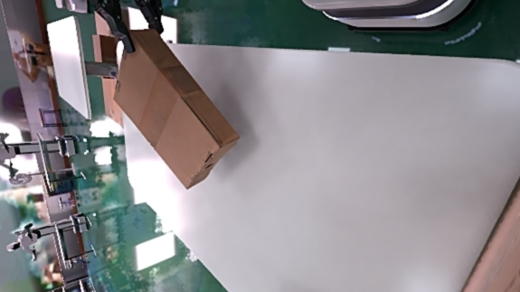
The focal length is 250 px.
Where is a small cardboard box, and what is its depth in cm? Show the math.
Position in the image: (145, 88)
Edges: (122, 50), (214, 166)
Span in the image = sqrt((214 - 122)^2 + (166 - 50)^2) = 148 px
Physical span: about 25.3 cm
Distance from the camera = focal length * physical span / span in the image = 250 * 25.3 / 148 = 42.7 cm
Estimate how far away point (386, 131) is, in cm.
30.5
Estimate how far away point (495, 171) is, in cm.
24.0
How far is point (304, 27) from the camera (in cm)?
108.7
